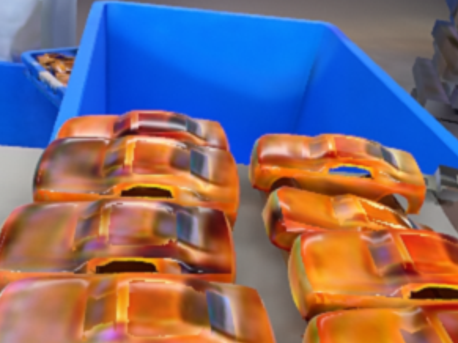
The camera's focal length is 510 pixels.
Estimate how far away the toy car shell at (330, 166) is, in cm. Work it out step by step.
Actual size ≈ 12.1 cm
Opposite edges: (251, 154), (424, 181)
Size in pixels = √((424 − 251)² + (181 − 154)²) = 175 px
Distance = focal length × actual size ÷ size in pixels = 510 × 12.1 ÷ 175 = 35.3 cm
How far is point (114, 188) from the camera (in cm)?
28.8
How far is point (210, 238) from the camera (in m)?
0.268
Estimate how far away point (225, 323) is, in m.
0.217
